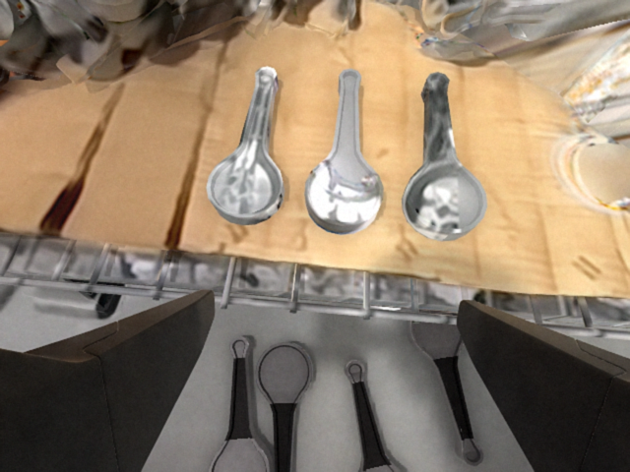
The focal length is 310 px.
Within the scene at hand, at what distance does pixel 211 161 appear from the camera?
24.7cm

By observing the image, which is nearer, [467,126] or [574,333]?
[574,333]

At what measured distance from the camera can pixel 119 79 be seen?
0.28 m

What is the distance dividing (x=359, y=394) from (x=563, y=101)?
320mm

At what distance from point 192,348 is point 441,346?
27.9 centimetres

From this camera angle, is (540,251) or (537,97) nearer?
(540,251)

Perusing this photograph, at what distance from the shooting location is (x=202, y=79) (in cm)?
28.0

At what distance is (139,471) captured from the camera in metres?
0.07

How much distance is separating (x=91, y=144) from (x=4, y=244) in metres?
0.11

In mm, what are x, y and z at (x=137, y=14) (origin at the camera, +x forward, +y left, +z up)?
(241, 138, 173)

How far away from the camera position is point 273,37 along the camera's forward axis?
300 millimetres

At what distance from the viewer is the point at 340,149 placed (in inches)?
9.32

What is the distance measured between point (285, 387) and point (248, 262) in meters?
0.14

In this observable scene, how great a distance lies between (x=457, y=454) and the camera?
11.08 inches

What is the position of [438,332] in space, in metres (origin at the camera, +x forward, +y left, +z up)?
(0.312, -0.124, -0.098)

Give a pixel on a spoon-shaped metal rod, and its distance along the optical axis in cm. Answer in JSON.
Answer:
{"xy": [274, 372], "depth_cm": 30.1}

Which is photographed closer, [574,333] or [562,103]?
[574,333]

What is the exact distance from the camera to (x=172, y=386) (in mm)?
83
